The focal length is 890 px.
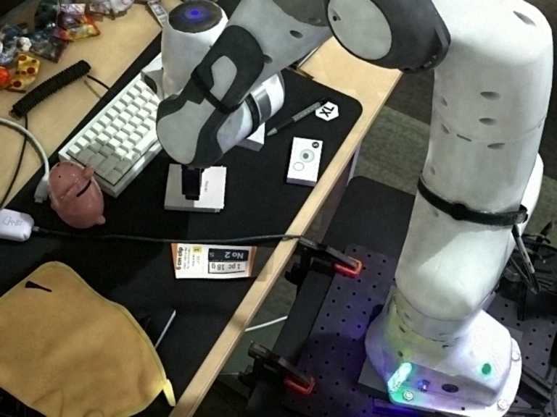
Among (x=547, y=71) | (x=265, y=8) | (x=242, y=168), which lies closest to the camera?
(x=547, y=71)

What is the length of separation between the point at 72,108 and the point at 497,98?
915mm

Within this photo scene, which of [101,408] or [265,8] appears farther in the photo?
[101,408]

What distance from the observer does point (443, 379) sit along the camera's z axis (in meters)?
1.206

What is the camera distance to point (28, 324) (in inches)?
48.51

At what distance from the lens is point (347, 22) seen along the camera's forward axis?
0.758 meters

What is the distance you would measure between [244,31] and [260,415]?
0.594 m

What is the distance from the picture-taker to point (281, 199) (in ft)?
4.760

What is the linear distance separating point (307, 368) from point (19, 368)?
40.9 centimetres

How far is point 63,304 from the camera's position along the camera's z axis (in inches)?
48.70

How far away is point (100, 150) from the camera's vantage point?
4.708 feet

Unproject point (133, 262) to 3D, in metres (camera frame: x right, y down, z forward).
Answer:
(-0.223, 0.083, 1.363)

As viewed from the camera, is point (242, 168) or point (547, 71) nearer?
point (547, 71)

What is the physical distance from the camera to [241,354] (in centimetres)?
210.9

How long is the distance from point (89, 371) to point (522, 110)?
685 millimetres

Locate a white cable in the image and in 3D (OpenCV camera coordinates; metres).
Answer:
(41, 189), at (-0.377, -0.031, 1.413)

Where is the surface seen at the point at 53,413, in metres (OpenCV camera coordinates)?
(-0.297, 0.271, 1.170)

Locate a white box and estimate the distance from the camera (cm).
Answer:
(308,151), 149.0 cm

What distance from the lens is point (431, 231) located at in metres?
0.933
